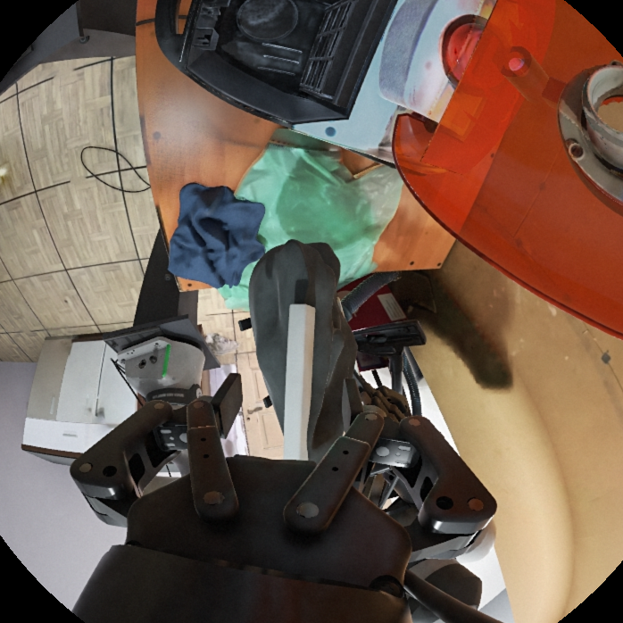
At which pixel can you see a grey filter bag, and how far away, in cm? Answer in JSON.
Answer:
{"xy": [292, 316], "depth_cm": 16.3}

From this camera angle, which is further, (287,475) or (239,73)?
(239,73)

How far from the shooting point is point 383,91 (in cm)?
15.4

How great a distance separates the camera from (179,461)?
0.430m

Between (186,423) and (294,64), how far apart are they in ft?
1.160

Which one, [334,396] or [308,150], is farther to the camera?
[308,150]

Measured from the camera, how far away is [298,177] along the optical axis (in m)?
0.333

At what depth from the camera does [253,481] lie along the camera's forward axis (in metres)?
0.073

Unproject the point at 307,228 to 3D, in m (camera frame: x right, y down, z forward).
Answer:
(-0.007, -0.129, 0.405)

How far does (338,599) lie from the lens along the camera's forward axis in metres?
0.024

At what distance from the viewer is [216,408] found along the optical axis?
0.117 meters

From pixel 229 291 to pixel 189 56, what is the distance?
0.371 meters

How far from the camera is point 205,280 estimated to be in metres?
0.391

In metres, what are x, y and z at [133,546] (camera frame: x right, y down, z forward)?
(-0.032, 0.041, 0.027)

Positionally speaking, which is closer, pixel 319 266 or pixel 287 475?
pixel 287 475

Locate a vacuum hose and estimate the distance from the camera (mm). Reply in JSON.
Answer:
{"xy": [376, 283], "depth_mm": 541}

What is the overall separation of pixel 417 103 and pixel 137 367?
2.137 feet

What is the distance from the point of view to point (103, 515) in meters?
0.056

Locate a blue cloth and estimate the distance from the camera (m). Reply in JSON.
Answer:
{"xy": [216, 245], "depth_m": 0.359}

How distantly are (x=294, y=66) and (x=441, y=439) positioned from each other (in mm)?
365
